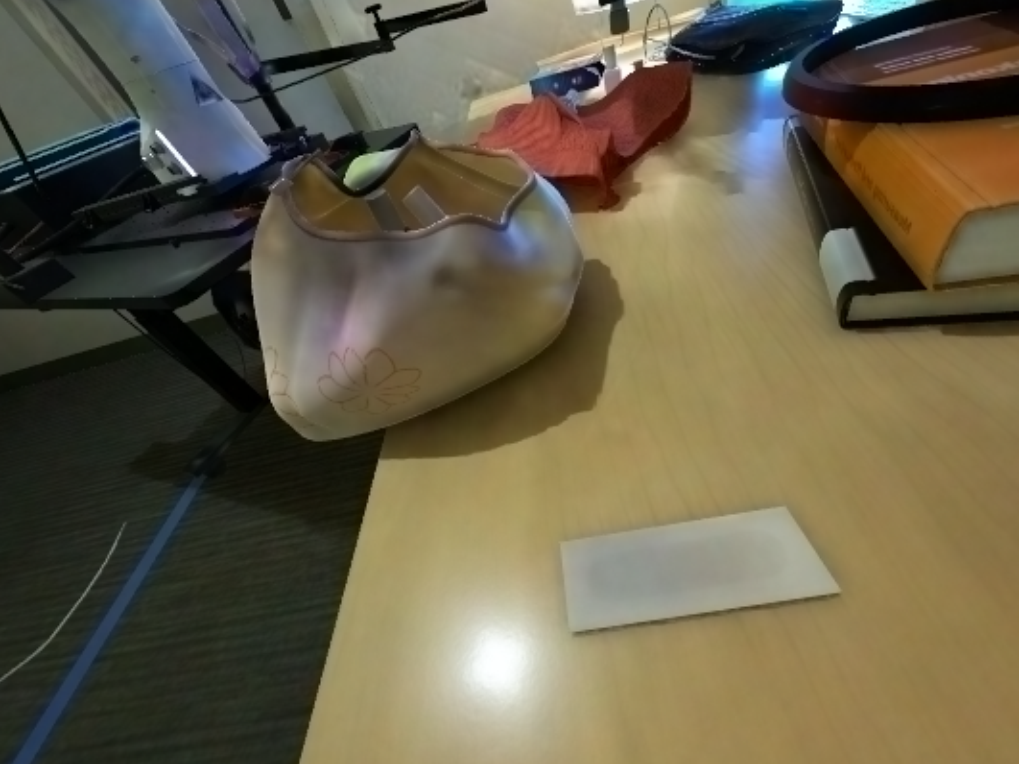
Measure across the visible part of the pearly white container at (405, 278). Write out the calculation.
Physical size ≈ 18.7 cm
Edge pixels: (255, 309), (579, 243)
Size in pixels = √((579 − 255)² + (309 − 243)²) = 331 px
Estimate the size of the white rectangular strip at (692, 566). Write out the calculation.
Physical size ≈ 9.6 cm
Edge pixels: (564, 586), (813, 549)
Size in pixels = √((813 − 564)² + (586 − 549)²) = 252 px
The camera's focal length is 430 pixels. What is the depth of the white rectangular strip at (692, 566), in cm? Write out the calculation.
Depth = focal length × physical size / size in pixels = 430 × 9.6 / 252 = 16.4 cm
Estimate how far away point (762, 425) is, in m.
0.207
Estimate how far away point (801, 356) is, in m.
0.230
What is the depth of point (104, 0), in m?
0.552
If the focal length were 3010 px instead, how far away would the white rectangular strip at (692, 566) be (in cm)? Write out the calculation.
Depth = focal length × physical size / size in pixels = 3010 × 9.6 / 252 = 114.7 cm
